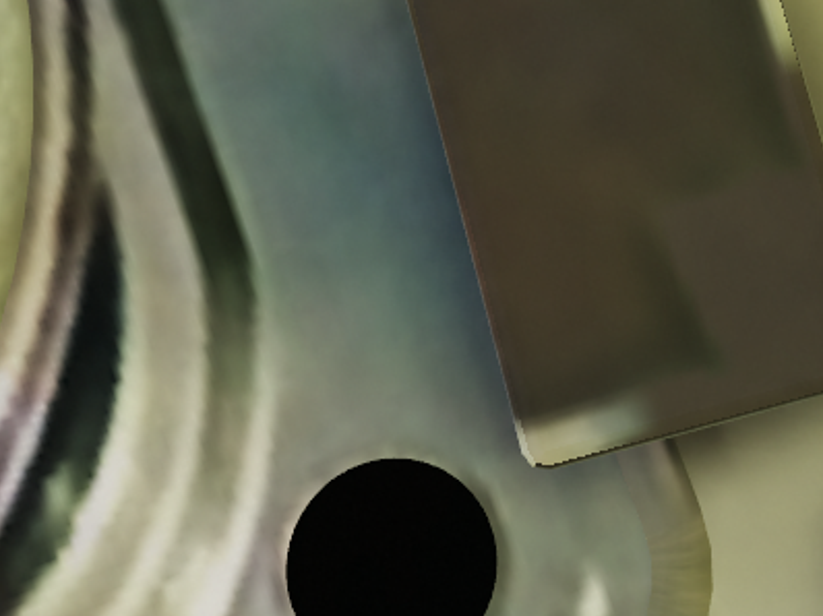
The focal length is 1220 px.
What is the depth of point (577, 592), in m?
0.230
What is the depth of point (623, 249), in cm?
21.4
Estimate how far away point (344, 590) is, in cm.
22.6
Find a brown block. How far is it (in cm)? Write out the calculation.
Position in the image: (580, 127)
Endpoints: (459, 208), (816, 116)
Size in the image = sqrt((816 - 459)**2 + (208 - 116)**2) = 369 px
True size ~ 6.7 cm
Depth = focal length * true size / size in the image = 1220 * 6.7 / 369 = 22.2 cm
